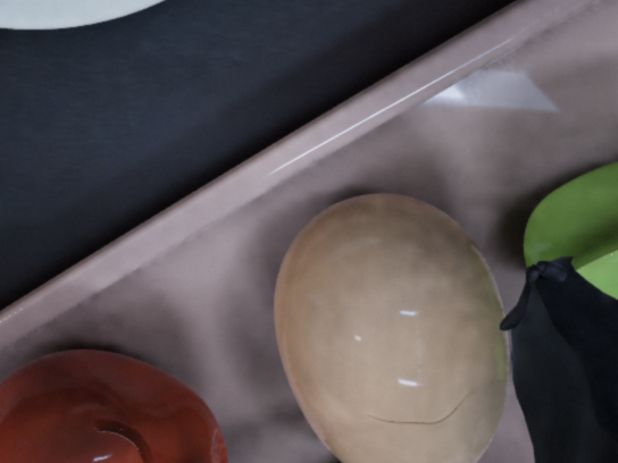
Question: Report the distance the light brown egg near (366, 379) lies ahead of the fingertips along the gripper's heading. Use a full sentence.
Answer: The fingertips would draw level with the light brown egg near (366, 379) after a forward move of 2.0 inches.

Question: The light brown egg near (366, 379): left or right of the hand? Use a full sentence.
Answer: The light brown egg near (366, 379) is positioned to the gripper's right.

